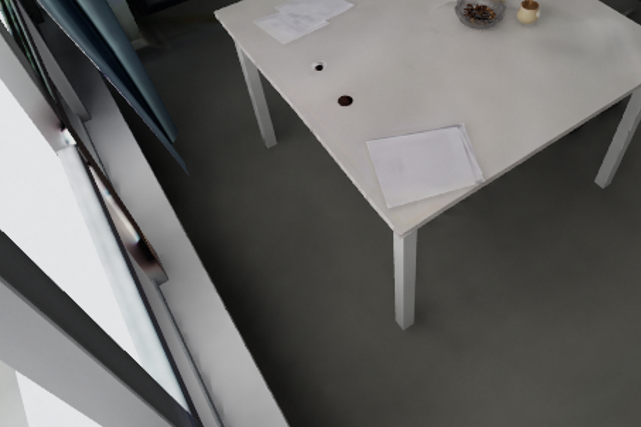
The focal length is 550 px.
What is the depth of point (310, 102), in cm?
175.6
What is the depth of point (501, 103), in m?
1.734
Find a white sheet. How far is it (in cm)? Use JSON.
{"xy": [275, 26], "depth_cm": 201.8}
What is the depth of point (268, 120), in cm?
250.3
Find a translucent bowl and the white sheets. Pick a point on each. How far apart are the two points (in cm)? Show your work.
Translucent bowl: pixel (486, 0), depth ≈ 204.0 cm
White sheets: pixel (432, 154), depth ≈ 159.7 cm
Offset in the image plane ≈ 60.3 cm
Depth offset = 204.0 − 159.7 = 44.3 cm
Total distance = √(offset in the image plane² + depth offset²) = √(60.3² + 44.3²) = 74.8 cm
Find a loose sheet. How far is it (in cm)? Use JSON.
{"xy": [323, 0], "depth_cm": 211.9}
